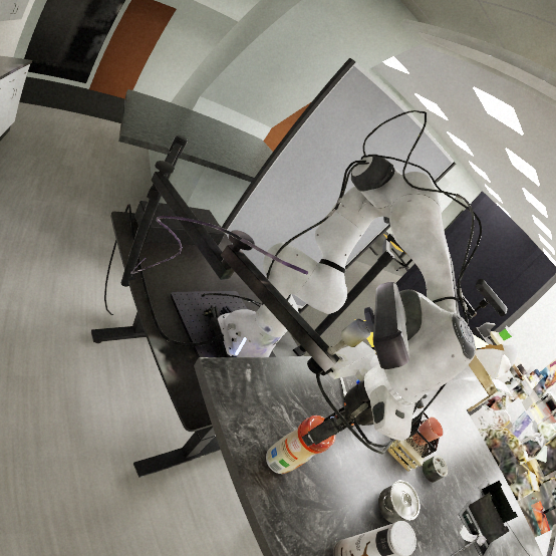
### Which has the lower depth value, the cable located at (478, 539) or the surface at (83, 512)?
The cable located at (478, 539).

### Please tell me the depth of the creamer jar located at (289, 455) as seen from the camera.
Approx. 58.0 cm.

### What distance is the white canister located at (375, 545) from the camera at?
Approx. 44.0 cm.

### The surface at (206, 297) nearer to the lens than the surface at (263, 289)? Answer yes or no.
No.

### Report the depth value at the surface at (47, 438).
Approx. 109.8 cm.

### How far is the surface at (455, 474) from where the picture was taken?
Approx. 92.1 cm.

